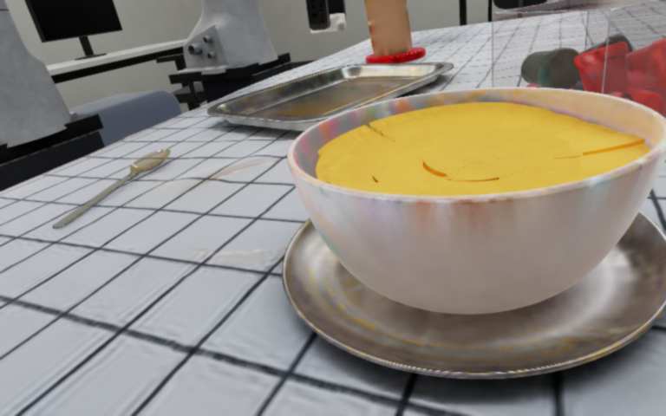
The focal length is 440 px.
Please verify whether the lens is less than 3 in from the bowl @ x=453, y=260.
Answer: No
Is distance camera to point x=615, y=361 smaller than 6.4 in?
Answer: Yes
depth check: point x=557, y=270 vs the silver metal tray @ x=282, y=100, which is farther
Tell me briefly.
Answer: Farther: the silver metal tray @ x=282, y=100
